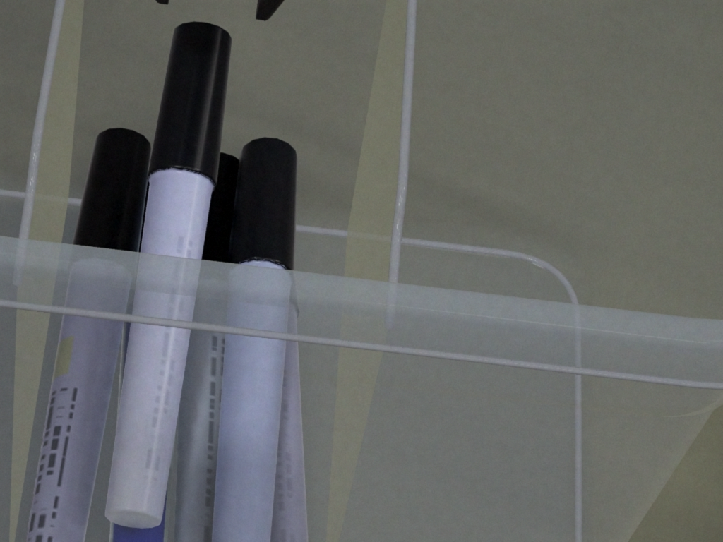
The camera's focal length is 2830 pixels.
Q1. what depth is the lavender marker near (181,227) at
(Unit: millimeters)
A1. The distance between the lens and the lavender marker near (181,227) is 728 mm.

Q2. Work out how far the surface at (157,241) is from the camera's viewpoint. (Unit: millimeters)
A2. The distance from the camera to the surface at (157,241) is 727 mm.

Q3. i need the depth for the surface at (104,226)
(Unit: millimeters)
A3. The scene depth at the surface at (104,226) is 759 mm.

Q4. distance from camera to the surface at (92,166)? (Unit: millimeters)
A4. The surface at (92,166) is at a depth of 775 mm.

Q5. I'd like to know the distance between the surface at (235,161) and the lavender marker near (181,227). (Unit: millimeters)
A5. The straight-line distance between the surface at (235,161) and the lavender marker near (181,227) is 62 mm.

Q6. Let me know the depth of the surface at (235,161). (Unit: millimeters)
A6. Seen from the camera, the surface at (235,161) lies at a depth of 786 mm.

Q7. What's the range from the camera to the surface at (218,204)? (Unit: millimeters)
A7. The distance between the lens and the surface at (218,204) is 775 mm.

